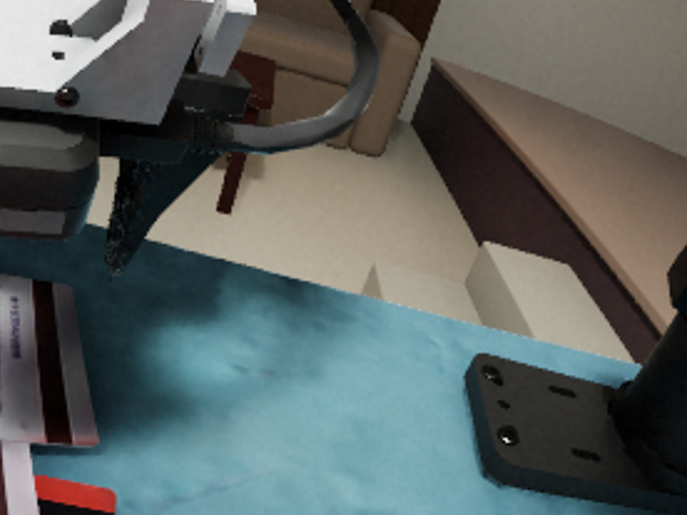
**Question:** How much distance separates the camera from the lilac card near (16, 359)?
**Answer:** 19.0 cm.

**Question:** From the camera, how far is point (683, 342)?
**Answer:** 23.3 cm.

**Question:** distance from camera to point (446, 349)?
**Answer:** 29.8 cm.

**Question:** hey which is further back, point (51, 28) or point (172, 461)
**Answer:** Point (172, 461).

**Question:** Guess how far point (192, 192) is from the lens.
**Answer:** 207.9 cm.

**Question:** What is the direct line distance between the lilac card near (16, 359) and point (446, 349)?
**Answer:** 19.1 cm.

